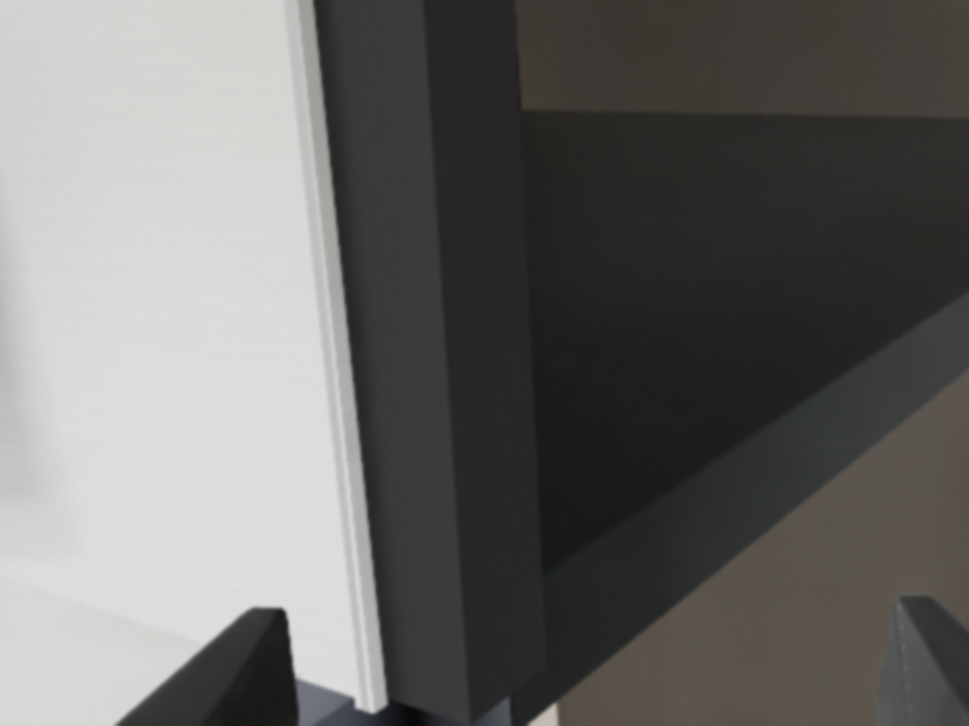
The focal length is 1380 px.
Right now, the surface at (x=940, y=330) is 32.9 centimetres from the gripper tips.
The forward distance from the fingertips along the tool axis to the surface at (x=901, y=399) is 25.1 centimetres.
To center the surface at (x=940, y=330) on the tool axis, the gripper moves 10.3 centimetres to the right and 13.7 centimetres down.
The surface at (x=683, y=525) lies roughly 18.3 centimetres from the fingertips.
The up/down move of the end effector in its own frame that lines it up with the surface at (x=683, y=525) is 10.7 centimetres down.
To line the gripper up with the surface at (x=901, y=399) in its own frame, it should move 8.6 centimetres to the right and 14.2 centimetres down.
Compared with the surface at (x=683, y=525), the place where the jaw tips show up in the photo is lower.
